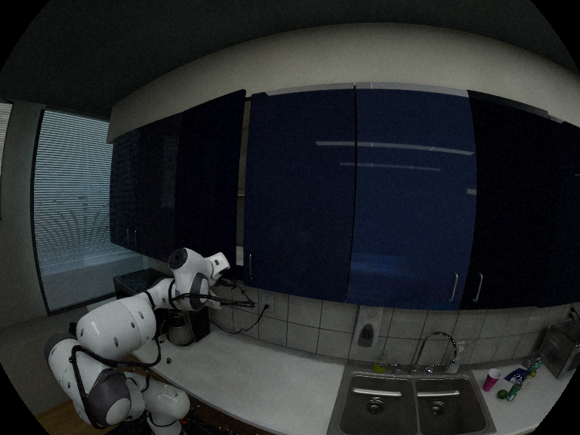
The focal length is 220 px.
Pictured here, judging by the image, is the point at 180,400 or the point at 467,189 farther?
the point at 467,189

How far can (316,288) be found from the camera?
809 mm

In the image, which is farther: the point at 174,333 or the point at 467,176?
the point at 174,333

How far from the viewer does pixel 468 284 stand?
1.985 ft

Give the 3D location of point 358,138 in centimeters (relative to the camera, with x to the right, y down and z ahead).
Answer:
(23.9, -27.6, 72.4)

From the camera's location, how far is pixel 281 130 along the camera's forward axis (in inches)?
32.30

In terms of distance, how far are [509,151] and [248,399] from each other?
5.037ft

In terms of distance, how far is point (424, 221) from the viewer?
2.173 ft

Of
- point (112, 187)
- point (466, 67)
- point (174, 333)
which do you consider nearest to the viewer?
point (466, 67)

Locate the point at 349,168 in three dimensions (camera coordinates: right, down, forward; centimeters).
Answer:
(20.6, -16.9, 74.4)

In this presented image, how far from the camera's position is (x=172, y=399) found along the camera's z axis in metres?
0.406

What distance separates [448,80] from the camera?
59.8cm

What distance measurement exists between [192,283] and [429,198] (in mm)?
784

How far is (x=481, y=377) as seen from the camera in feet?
2.330

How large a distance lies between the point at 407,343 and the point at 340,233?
869 millimetres

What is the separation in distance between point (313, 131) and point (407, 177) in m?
0.375

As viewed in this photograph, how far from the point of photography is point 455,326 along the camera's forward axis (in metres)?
0.915
